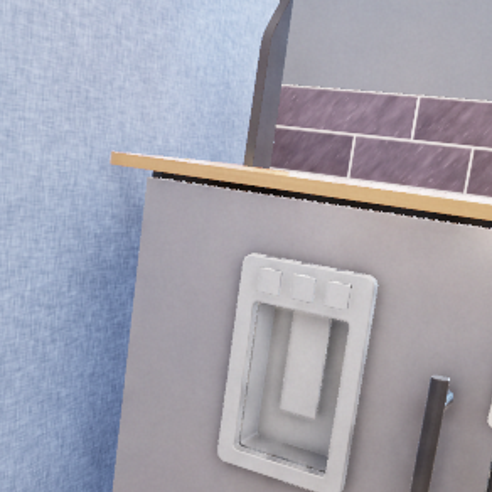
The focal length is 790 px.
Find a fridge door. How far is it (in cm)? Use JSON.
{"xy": [379, 326], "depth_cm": 63.1}
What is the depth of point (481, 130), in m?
0.804
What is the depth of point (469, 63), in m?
0.803
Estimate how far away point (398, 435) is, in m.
0.633
